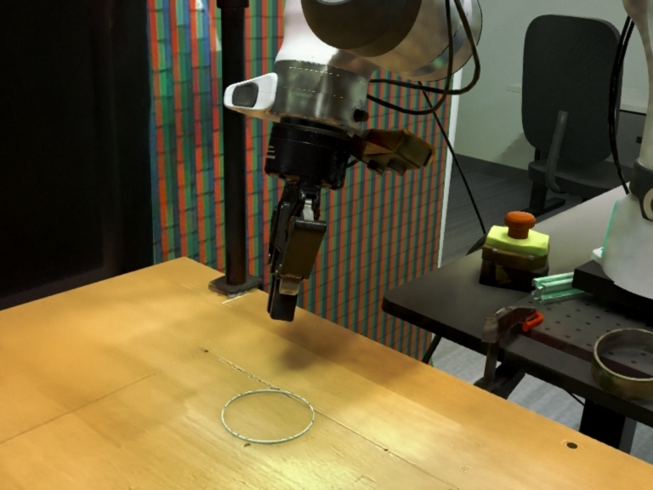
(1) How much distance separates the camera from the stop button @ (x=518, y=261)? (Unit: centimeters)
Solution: 95.5 cm
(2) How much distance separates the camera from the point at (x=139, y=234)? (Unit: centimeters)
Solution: 113.6 cm
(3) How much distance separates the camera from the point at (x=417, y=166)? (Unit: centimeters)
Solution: 64.8 cm
